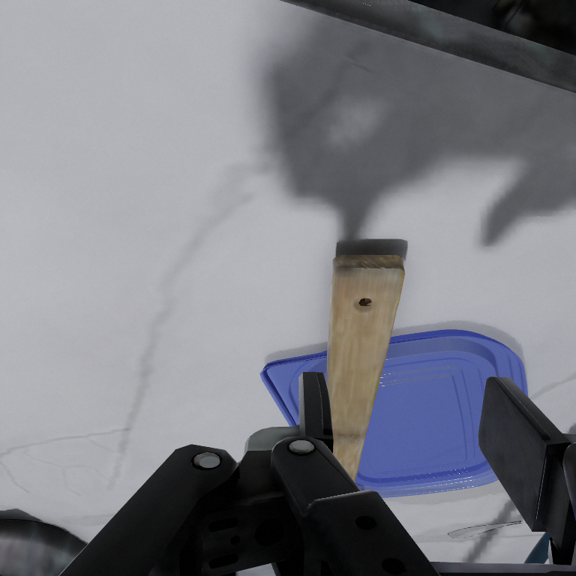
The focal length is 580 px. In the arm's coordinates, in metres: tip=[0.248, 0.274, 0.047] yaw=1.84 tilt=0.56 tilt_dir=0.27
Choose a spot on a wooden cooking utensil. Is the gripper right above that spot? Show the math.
Wooden cooking utensil: pixel (350, 340)
Spot straight below the gripper: (374, 219)
Offset right in the picture ≈ -0.004 m
Offset up in the picture ≈ -0.052 m
Picture right, in the arm's axes = (cos(yaw), sin(yaw)) = (cos(1.84), sin(1.84)) = (-0.266, 0.964)
Picture up, in the arm's axes = (-sin(yaw), cos(yaw)) = (-0.964, -0.266)
Move = offset right × picture right + offset up × picture up = -0.004 × (-0.266, 0.964) + (-0.052) × (-0.964, -0.266) = (0.051, 0.010) m
New position = tip + move = (0.248, 0.274) + (0.051, 0.010) = (0.299, 0.284) m
Distance to move = √(0.051² + 0.010²) = 0.052 m
Lined up (within 0.02 m)? 0.052 ≥ 0.02, so no
